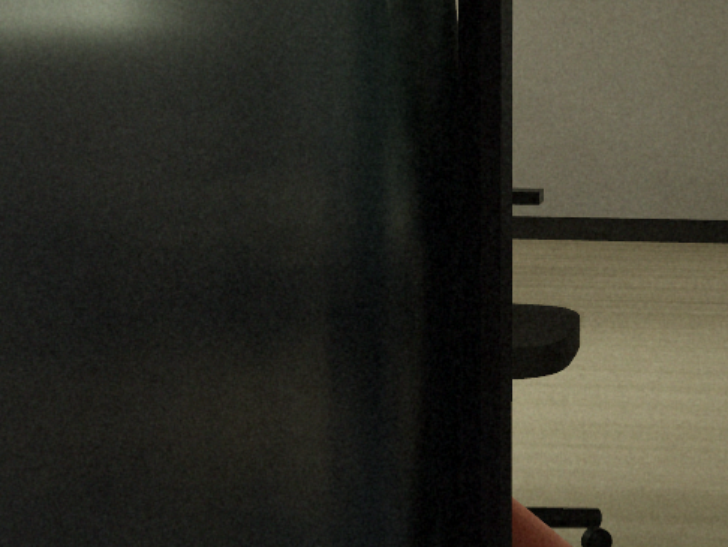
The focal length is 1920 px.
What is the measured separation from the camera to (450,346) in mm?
175

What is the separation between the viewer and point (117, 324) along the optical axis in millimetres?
109

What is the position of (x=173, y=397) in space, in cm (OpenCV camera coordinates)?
(-1.2, 0.8, 11.7)

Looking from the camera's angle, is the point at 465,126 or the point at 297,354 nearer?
the point at 297,354

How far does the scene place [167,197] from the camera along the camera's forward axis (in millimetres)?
115

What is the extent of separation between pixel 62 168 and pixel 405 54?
0.066m

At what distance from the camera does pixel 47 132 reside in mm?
100

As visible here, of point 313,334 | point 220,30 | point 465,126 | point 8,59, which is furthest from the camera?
point 465,126

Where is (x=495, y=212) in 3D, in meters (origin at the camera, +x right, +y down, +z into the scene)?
(0.012, -0.005, 0.168)

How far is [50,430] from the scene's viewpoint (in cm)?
10.1

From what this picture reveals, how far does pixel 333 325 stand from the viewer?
0.484 ft

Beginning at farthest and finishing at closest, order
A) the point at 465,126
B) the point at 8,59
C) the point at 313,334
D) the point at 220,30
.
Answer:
1. the point at 465,126
2. the point at 313,334
3. the point at 220,30
4. the point at 8,59

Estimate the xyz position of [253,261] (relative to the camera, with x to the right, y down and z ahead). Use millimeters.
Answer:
(-7, -1, 130)

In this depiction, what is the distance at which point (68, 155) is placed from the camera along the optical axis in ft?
0.336

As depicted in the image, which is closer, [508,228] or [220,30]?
[220,30]

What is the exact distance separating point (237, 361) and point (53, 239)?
29 millimetres

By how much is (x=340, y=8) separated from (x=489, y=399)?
41 millimetres

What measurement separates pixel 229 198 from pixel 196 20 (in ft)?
0.041

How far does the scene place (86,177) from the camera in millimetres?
105

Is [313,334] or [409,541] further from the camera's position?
[409,541]

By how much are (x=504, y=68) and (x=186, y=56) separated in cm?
5.5

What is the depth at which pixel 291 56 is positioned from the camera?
13.6 centimetres
